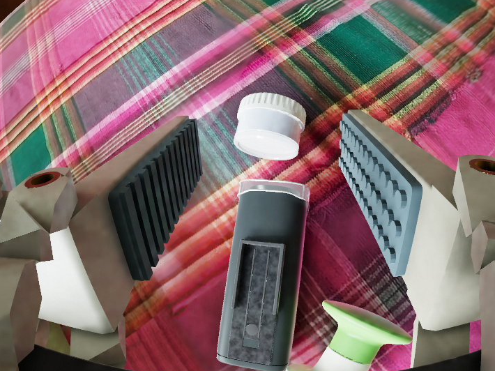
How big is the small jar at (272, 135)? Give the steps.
True size ≈ 2.5 cm
Endpoints: (237, 127), (299, 141)
Apparent size = √((299 − 237)² + (141 − 127)²) = 64 px
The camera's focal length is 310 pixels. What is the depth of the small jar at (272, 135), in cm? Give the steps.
Distance from the camera = focal length × true size / apparent size = 310 × 2.5 / 64 = 12.1 cm
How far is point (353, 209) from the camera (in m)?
0.126
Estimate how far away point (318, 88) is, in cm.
15.0
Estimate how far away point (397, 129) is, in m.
0.136
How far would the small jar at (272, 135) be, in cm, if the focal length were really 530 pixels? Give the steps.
Distance from the camera = focal length × true size / apparent size = 530 × 2.5 / 64 = 20.7 cm
